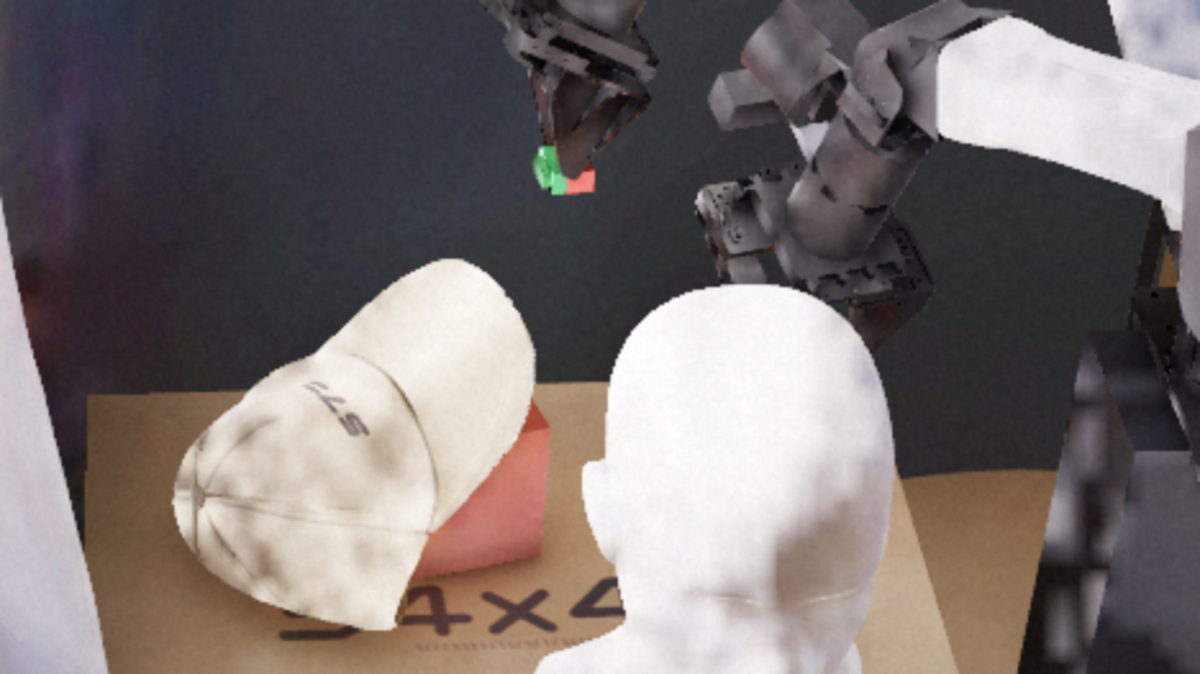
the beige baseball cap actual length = 0.24 meters
